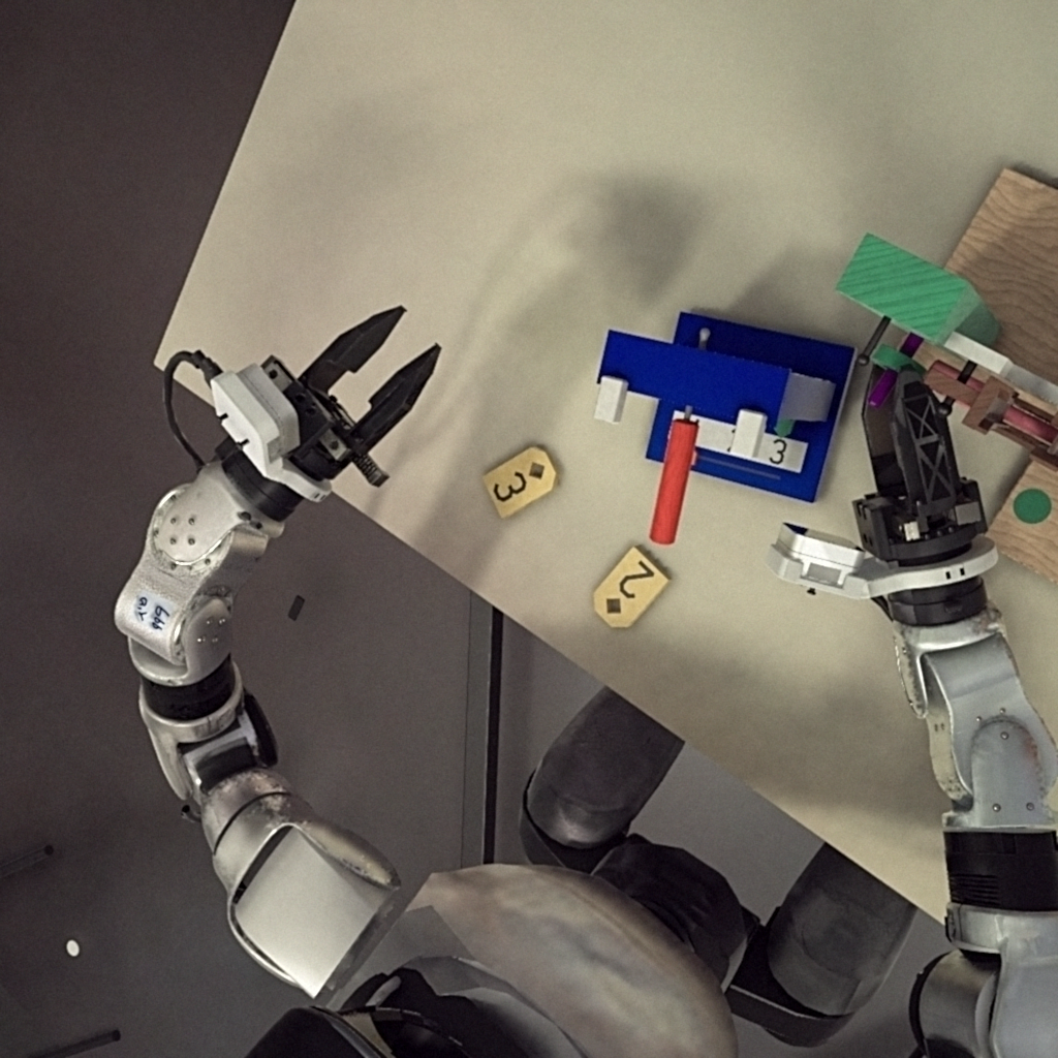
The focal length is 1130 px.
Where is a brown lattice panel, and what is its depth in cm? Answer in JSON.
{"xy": [983, 415], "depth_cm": 53.0}
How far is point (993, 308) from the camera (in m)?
0.700
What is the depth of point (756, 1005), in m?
0.892
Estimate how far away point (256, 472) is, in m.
0.663
